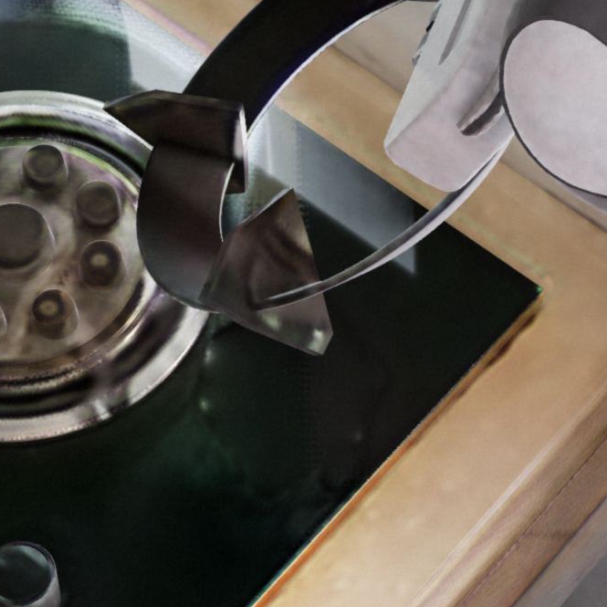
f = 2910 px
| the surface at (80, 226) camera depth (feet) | 5.4 |
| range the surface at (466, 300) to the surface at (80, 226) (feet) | 0.7 |
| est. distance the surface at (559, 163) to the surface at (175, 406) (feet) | 2.1 |
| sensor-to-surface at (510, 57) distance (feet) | 3.3 |
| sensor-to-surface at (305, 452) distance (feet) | 5.2 |
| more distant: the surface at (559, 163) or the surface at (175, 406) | surface at (175, 406) |
